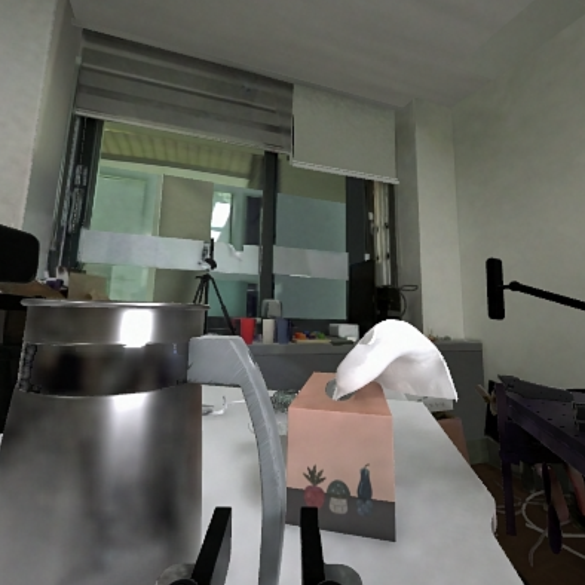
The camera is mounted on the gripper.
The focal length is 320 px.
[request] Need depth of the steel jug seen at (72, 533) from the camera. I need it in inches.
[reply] 4.7 in.
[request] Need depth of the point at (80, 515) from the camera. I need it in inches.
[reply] 4.8 in.
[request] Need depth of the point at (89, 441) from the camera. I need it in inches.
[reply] 4.9 in.
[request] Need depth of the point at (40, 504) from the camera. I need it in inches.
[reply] 4.7 in.
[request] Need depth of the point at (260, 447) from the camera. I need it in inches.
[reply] 5.9 in.
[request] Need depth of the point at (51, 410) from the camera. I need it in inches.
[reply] 4.9 in.
